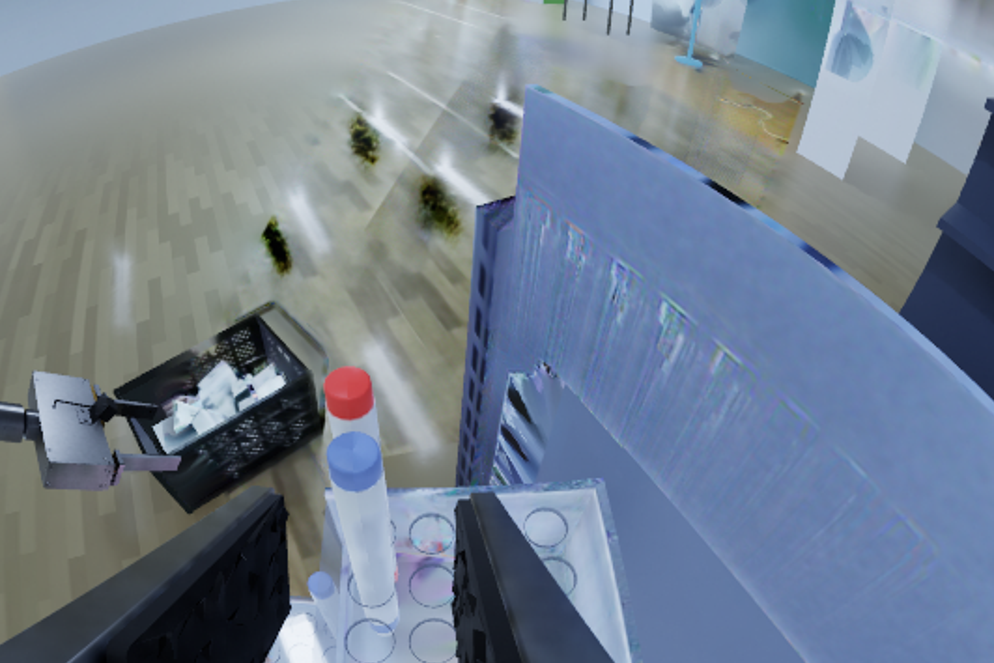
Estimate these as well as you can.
Input: how far forward must the claw go to be level with the surface at (382, 488)
In cm, please. Answer in JSON.
Output: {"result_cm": 1.7}
Input: how far forward must the claw go to be level with the white marker near (372, 566)
In cm, please. Answer in JSON.
Output: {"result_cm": 3.7}
Input: how far forward must the claw go to be level with the surface at (372, 492)
In cm, please. Answer in JSON.
Output: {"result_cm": 1.4}
Input: how far forward must the claw go to be level with the surface at (333, 421)
In cm, please. Answer in JSON.
Output: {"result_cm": 2.7}
Input: Would you say the end effector should go up or down, in its camera view, to point directly at the white marker near (372, 566)? Answer in JSON.
Output: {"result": "down"}
